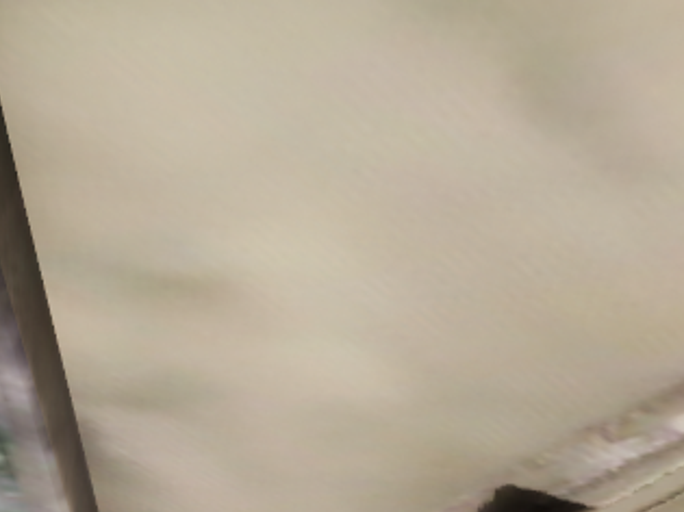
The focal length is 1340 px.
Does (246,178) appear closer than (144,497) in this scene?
Yes

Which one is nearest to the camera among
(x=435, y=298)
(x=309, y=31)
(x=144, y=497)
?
(x=309, y=31)

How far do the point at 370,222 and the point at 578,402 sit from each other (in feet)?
0.152

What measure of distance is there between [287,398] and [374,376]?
0.015m

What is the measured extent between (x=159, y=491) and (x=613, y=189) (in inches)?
4.06

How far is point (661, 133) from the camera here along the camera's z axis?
0.148 metres

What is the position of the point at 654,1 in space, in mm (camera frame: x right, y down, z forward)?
(30, -25, 134)

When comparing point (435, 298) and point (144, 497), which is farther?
point (144, 497)

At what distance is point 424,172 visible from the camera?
0.156 m

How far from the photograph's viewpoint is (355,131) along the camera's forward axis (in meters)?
0.152

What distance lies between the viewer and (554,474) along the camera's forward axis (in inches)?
8.10

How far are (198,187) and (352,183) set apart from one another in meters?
0.019

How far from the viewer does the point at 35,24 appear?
14.4 centimetres

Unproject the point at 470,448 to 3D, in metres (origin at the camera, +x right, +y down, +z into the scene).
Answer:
(0.019, 0.029, 0.202)

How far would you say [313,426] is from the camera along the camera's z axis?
202 mm

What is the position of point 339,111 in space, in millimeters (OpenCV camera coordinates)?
(0, -16, 150)

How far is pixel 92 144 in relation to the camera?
0.518 ft

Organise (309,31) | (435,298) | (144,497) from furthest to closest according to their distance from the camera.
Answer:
(144,497) > (435,298) > (309,31)

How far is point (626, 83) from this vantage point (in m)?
0.143

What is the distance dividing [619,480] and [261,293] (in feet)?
0.218

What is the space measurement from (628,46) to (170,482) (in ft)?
0.380

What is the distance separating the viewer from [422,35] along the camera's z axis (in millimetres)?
140
